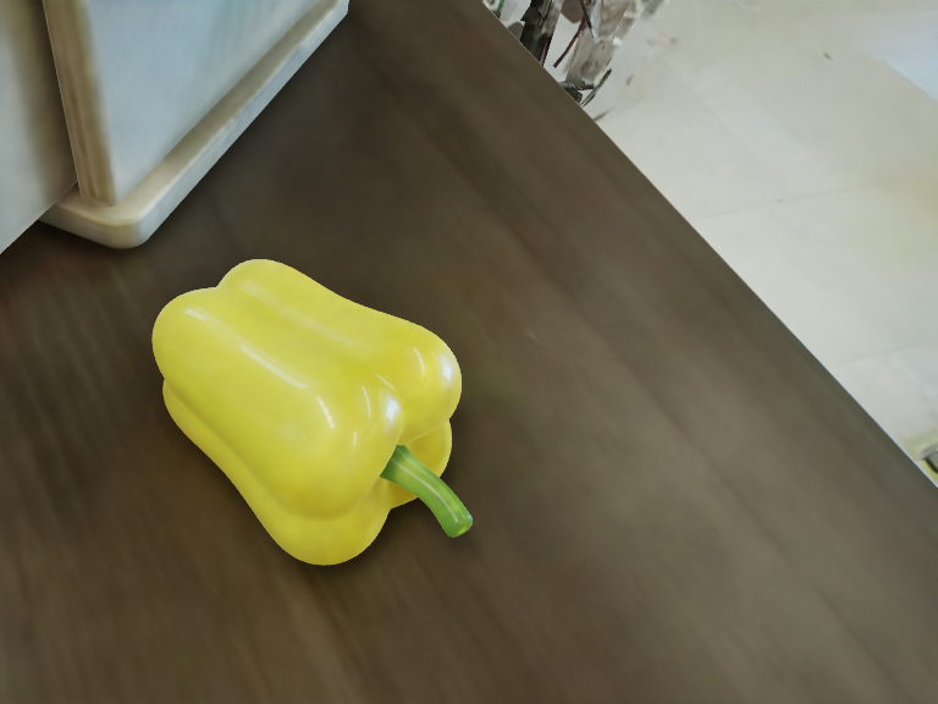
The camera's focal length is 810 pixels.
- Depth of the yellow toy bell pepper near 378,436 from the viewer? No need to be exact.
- about 5 in
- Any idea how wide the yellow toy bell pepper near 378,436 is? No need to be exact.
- about 2 in
